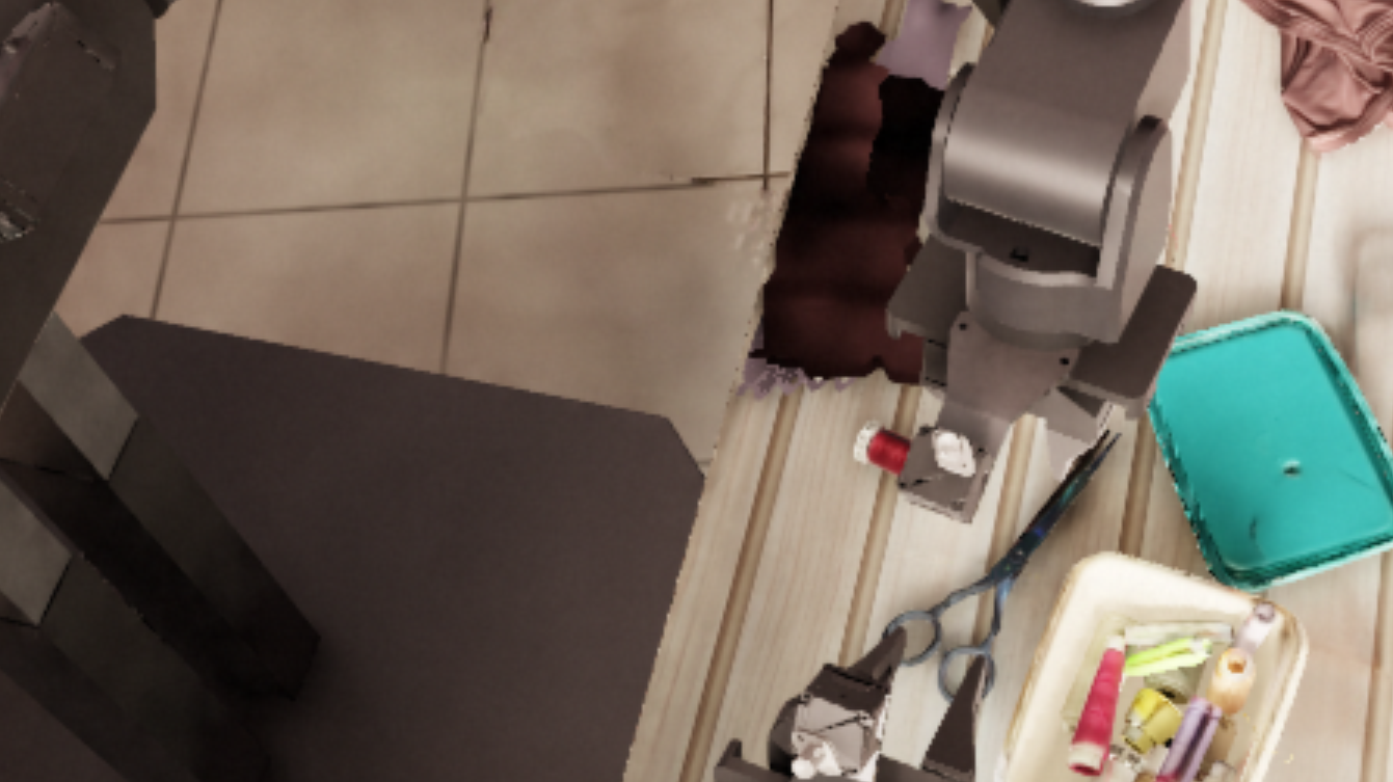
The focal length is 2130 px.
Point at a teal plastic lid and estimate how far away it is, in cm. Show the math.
Position in the image: (1316, 478)
Endpoints: (1175, 484), (1370, 409)
Span in pixels = √((1370 - 1175)² + (484 - 409)²) = 209 px
Real span ≈ 9.6 cm
Distance = focal length · real span / span in pixels = 2130 · 9.6 / 209 = 97.8 cm
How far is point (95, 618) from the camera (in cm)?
127.7
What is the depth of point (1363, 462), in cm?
96.3
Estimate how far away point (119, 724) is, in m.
1.361
